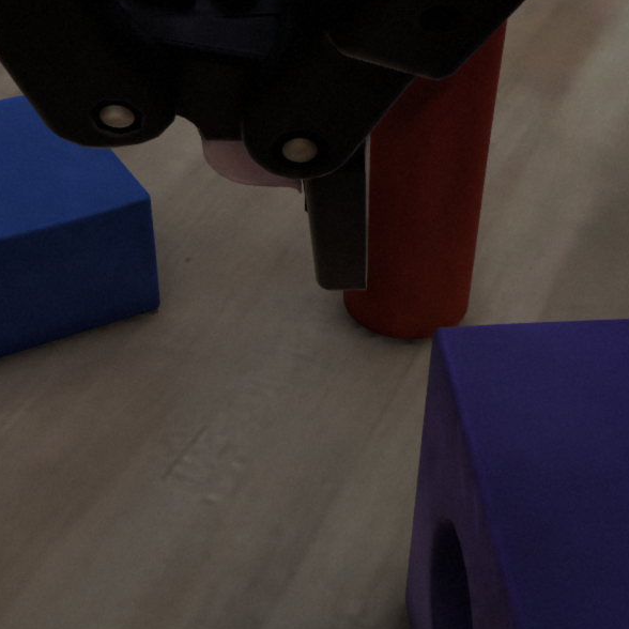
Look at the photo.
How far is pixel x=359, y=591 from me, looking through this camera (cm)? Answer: The depth is 24.8 centimetres.
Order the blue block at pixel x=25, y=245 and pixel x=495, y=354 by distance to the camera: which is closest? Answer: Pixel x=495, y=354.
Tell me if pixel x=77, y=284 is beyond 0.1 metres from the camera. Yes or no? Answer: yes
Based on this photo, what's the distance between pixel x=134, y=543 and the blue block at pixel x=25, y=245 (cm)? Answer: Somewhere around 8.6 centimetres.
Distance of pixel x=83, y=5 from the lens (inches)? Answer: Around 3.9 inches.
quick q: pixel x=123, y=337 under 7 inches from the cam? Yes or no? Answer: no
